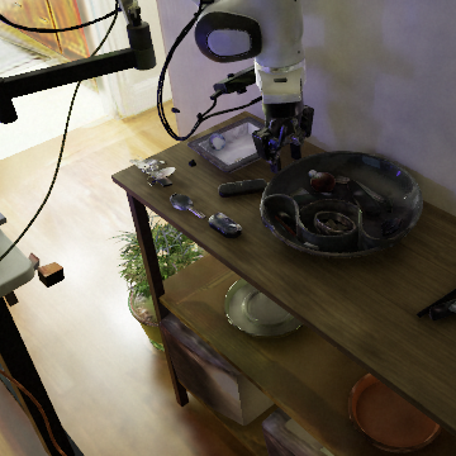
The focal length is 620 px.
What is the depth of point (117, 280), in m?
2.103
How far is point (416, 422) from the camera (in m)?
1.154
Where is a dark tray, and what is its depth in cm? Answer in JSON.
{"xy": [359, 167], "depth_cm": 117.5}
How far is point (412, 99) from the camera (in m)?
1.049
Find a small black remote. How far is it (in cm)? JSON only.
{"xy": [253, 185], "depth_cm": 117.1}
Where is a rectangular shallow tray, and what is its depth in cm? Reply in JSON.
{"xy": [245, 148], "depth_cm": 129.0}
